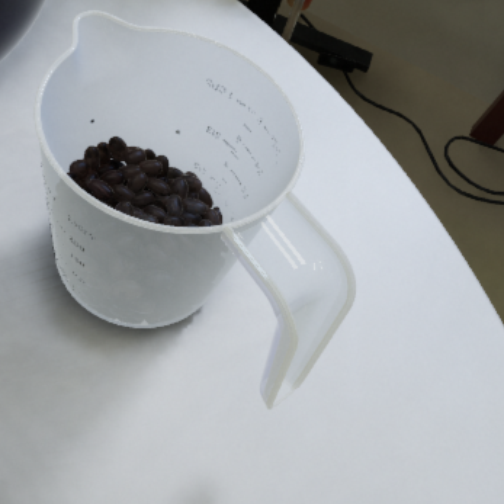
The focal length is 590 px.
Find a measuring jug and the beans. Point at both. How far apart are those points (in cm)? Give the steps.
Measuring jug: pixel (236, 156), depth ~ 22.9 cm
Beans: pixel (138, 190), depth ~ 22.9 cm
Difference in the image plane ~ 4.0 cm
Depth difference = 22.9 - 22.9 = 0.0 cm
Straight-line distance = sqrt(difference in the image plane**2 + depth difference**2) = sqrt(4.0**2 + 0.0**2) = 4.0 cm
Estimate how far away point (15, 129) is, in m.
0.271
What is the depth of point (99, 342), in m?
0.221
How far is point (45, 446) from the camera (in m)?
0.196
